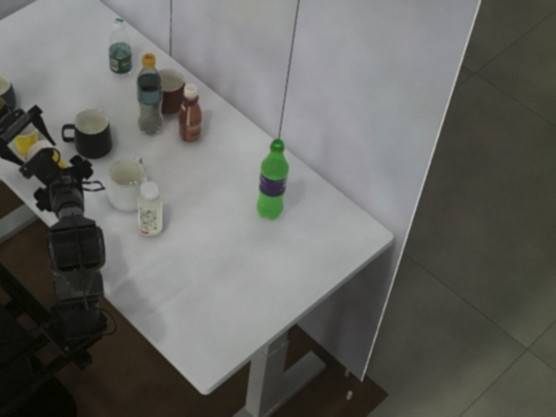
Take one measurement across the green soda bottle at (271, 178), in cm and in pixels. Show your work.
Physical size ≈ 6.1 cm
Opposite edges: (259, 177), (287, 180)
Size in the image = √((287 − 259)² + (180 − 177)²) = 28 px
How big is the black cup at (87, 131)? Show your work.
Physical size ≈ 11.7 cm
Opposite edges: (76, 116), (105, 155)
Size in the image = √((105 − 76)² + (155 − 116)²) = 49 px
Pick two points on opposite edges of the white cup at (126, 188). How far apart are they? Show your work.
Physical size ≈ 12.0 cm
Opposite edges: (126, 211), (128, 159)
Size in the image = √((128 − 126)² + (211 − 159)²) = 52 px
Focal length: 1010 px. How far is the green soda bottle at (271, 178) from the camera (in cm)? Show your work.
Distance from the camera = focal length × physical size / size in the image = 1010 × 6.1 / 28 = 220.0 cm
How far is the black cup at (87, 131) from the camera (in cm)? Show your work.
Distance from the camera = focal length × physical size / size in the image = 1010 × 11.7 / 49 = 241.2 cm
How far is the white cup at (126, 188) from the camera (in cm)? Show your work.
Distance from the camera = focal length × physical size / size in the image = 1010 × 12.0 / 52 = 233.1 cm
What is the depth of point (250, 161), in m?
2.447
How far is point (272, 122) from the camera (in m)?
2.457
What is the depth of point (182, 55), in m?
2.615
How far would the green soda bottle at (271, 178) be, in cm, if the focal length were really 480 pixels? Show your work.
Distance from the camera = focal length × physical size / size in the image = 480 × 6.1 / 28 = 104.6 cm
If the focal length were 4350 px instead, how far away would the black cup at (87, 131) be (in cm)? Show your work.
Distance from the camera = focal length × physical size / size in the image = 4350 × 11.7 / 49 = 1038.7 cm
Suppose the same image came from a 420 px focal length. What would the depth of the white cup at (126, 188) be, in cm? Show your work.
Distance from the camera = focal length × physical size / size in the image = 420 × 12.0 / 52 = 96.9 cm
